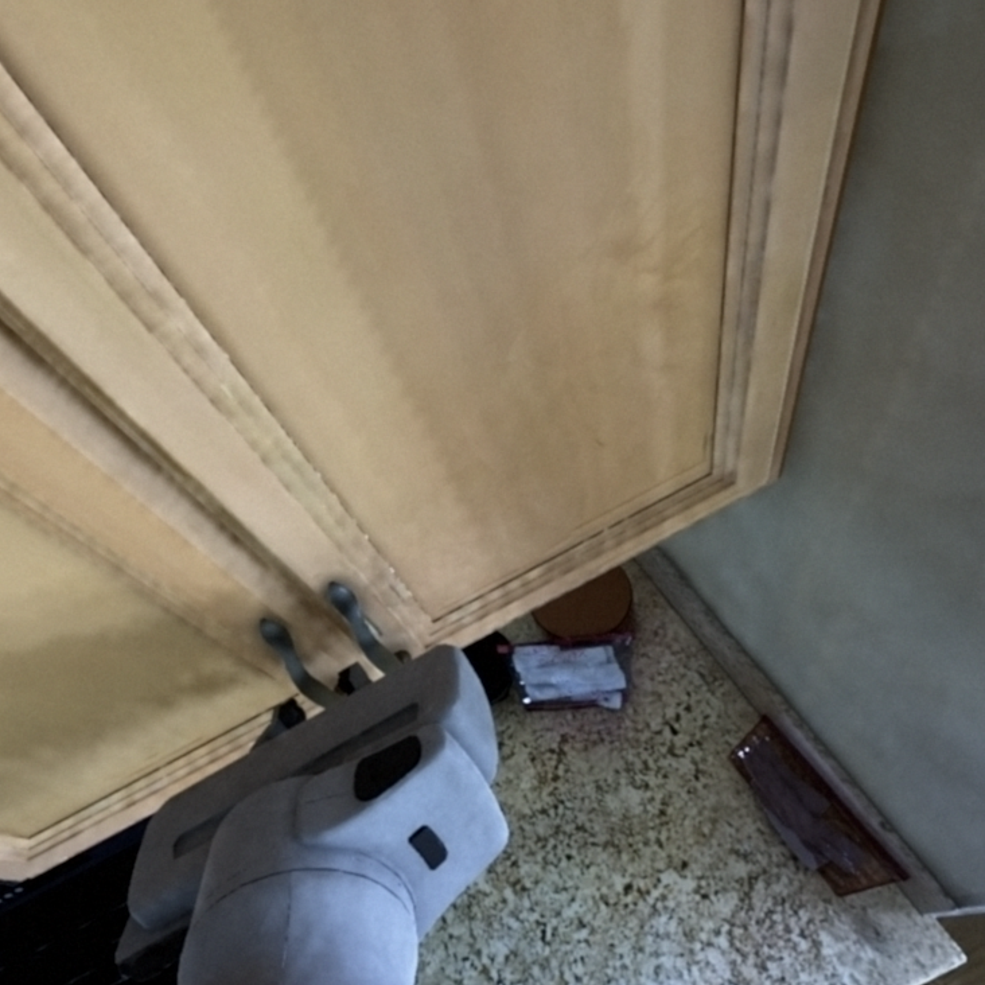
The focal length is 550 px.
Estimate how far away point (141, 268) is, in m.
0.198
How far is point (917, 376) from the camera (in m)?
0.315
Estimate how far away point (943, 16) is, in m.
0.225
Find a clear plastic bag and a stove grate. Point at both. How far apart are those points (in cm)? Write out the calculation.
Clear plastic bag: at (553, 677), depth ≈ 84.4 cm
Stove grate: at (61, 969), depth ≈ 86.7 cm
Offset in the image plane ≈ 89.6 cm
Depth offset = 86.7 - 84.4 = 2.3 cm
Straight-line distance = √(offset in the image plane² + depth offset²) = √(89.6² + 2.3²) = 89.6 cm
